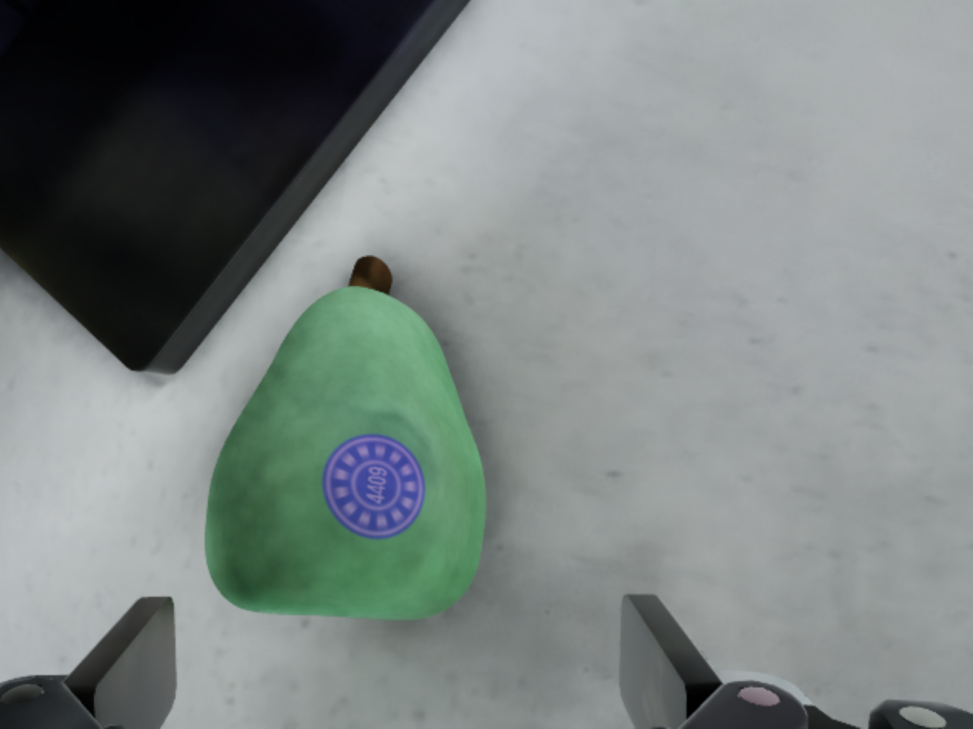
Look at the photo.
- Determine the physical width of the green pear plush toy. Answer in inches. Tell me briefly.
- For the green pear plush toy, the width is 2.2 inches.
